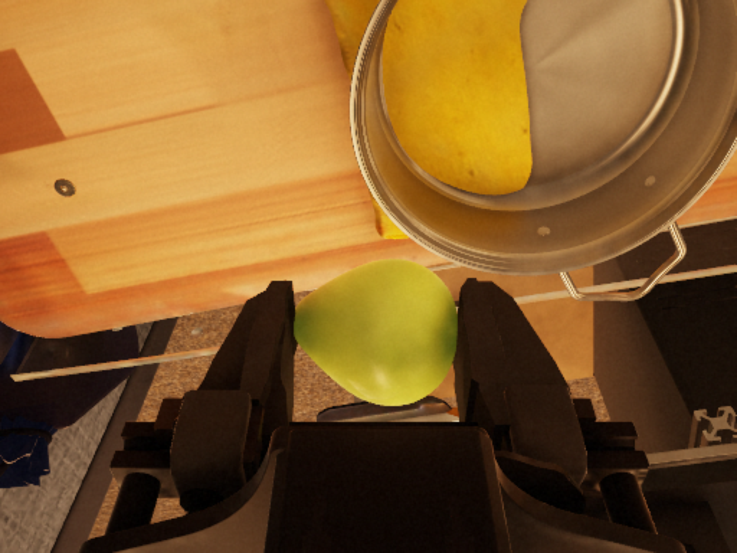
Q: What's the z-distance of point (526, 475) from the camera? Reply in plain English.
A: From the lens, point (526, 475) is about 10.5 centimetres away.
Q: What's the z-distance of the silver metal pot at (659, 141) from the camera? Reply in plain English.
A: From the lens, the silver metal pot at (659, 141) is about 18.7 centimetres away.
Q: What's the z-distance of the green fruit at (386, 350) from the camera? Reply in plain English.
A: From the lens, the green fruit at (386, 350) is about 13.6 centimetres away.
